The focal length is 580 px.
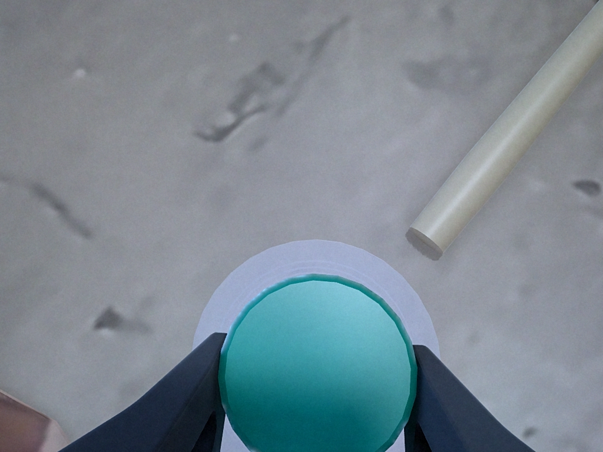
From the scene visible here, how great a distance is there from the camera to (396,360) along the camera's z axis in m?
0.10

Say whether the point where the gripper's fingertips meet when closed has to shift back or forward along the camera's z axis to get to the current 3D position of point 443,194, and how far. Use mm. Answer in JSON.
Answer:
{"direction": "forward", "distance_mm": 209}

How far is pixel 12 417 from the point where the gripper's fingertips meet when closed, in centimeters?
28.0

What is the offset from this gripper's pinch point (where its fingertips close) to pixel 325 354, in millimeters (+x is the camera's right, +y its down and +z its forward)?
(1, -5, -16)

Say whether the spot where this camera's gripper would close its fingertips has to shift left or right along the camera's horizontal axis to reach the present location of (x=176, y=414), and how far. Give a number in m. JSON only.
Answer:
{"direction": "left", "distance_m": 0.020}

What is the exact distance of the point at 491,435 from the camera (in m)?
0.08

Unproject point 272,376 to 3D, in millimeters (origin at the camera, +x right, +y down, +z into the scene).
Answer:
(-5, 26, 100)

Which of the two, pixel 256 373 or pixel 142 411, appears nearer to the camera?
pixel 142 411

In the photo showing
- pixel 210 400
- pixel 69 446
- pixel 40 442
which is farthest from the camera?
pixel 40 442

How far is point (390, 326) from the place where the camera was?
102mm

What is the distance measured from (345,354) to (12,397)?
297 mm

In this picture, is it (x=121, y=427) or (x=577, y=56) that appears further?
(x=577, y=56)

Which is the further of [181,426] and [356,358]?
[356,358]

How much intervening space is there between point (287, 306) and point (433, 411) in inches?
1.17

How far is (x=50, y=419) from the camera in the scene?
0.33 meters

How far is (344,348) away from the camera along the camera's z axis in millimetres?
101

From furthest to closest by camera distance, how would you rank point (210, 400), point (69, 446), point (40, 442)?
point (40, 442) > point (210, 400) > point (69, 446)

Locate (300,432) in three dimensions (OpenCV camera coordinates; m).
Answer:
(0.000, 0.035, 0.098)

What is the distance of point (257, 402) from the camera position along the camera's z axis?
0.326 ft

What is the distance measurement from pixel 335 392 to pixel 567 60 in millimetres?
296

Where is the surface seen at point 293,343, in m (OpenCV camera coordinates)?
(-0.001, 0.020, 0.101)

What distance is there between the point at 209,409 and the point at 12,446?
28.5cm

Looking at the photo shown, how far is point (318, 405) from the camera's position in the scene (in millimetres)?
99

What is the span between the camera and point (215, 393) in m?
0.10

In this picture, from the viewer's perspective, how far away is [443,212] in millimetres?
320
